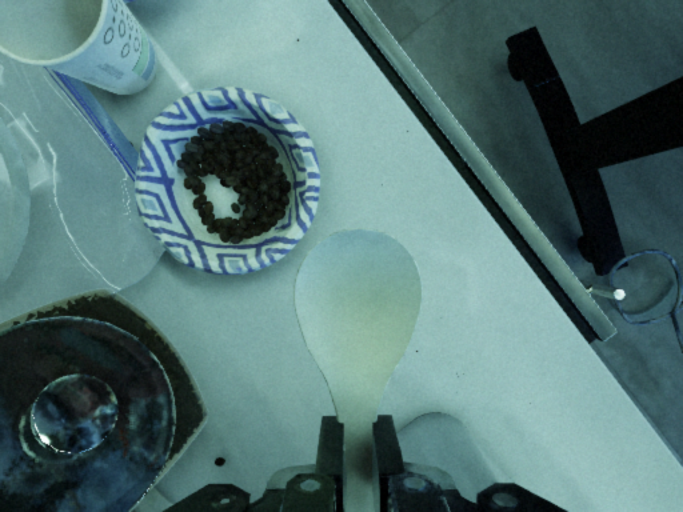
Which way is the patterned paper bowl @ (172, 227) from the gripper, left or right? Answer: left
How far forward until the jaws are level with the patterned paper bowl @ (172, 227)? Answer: around 9.8 in
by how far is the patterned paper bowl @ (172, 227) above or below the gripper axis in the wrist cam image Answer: 2.6 in up
